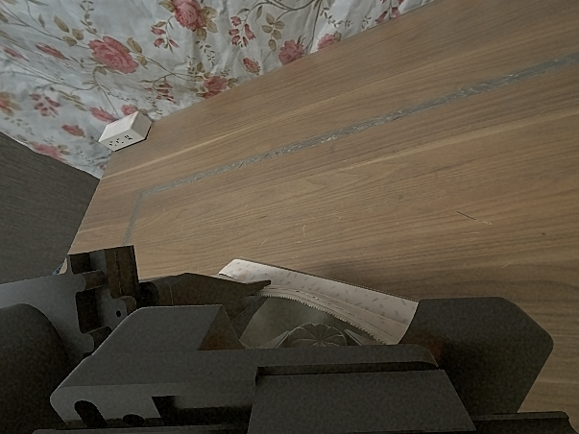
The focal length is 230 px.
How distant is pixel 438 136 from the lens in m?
0.319

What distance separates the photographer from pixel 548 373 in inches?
7.35

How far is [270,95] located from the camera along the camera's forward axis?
21.39 inches

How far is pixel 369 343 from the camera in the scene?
0.100m

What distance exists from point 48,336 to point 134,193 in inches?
24.79

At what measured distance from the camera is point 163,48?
20.60 inches

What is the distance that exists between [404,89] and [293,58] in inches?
12.03

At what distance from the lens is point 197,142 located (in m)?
0.599

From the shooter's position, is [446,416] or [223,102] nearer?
[446,416]

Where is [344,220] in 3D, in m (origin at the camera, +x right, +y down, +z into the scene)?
(0.085, 0.003, 0.337)

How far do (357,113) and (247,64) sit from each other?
33.3cm

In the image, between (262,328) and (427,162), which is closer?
(262,328)

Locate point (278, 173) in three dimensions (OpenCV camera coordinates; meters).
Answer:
(-0.015, -0.084, 0.434)

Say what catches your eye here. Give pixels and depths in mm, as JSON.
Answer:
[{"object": "white power strip", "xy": [139, 129], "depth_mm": 711}]

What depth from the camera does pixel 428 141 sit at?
0.323 meters

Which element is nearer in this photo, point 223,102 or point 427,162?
point 427,162

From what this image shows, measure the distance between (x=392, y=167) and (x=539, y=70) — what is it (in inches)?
9.39

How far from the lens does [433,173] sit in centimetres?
30.2
